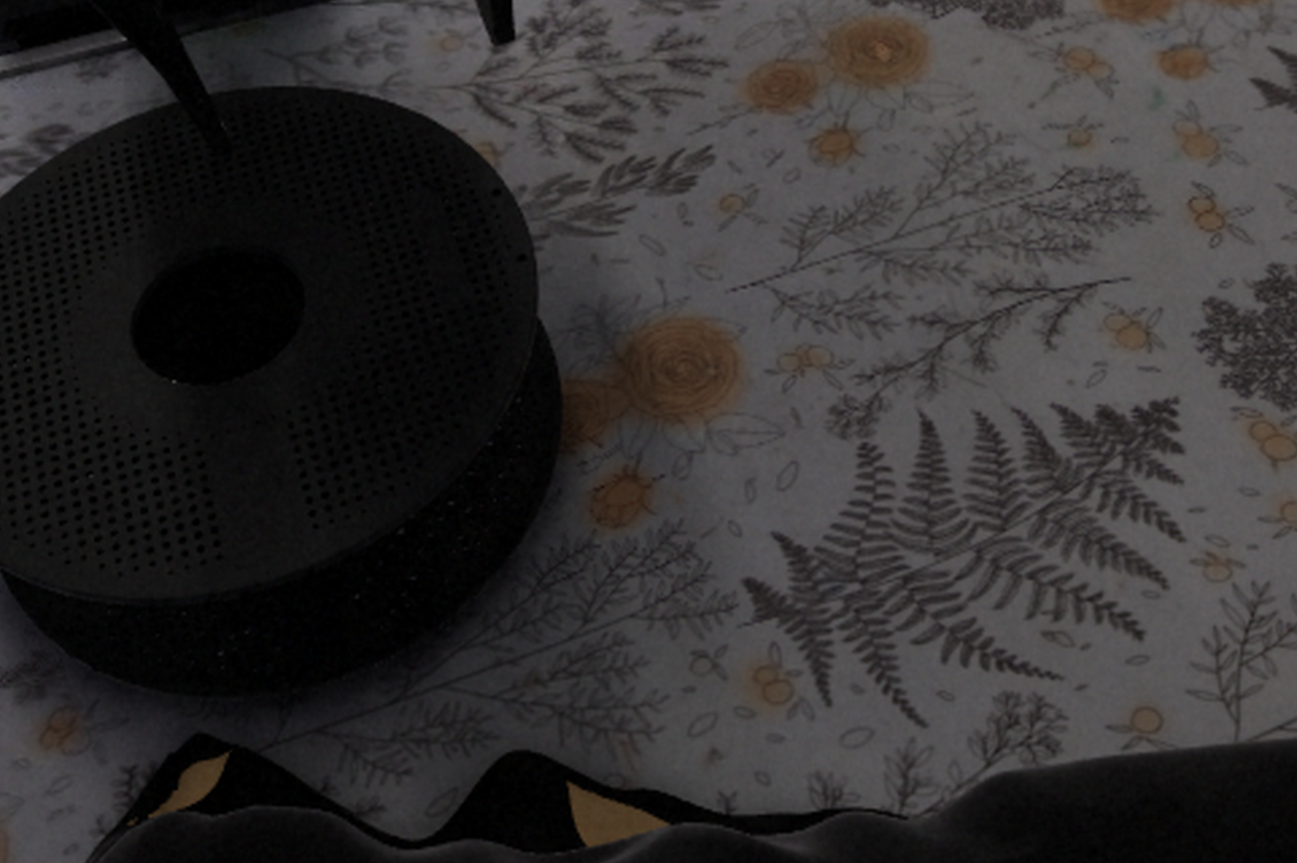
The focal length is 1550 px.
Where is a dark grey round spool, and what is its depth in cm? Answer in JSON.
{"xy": [119, 330], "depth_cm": 48.3}
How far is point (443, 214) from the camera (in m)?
0.498
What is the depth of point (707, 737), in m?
0.461
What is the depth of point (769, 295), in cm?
55.3
